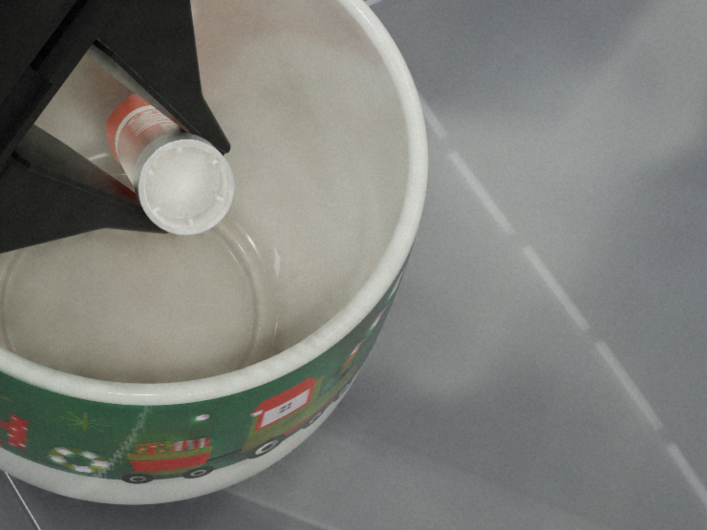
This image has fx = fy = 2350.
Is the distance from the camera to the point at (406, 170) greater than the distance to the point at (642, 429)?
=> nope
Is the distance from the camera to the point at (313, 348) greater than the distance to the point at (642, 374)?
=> nope
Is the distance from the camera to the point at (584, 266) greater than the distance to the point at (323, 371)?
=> yep
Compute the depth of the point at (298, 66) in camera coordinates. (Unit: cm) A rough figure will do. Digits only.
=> 54
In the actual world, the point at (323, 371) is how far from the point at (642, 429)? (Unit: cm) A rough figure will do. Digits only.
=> 12
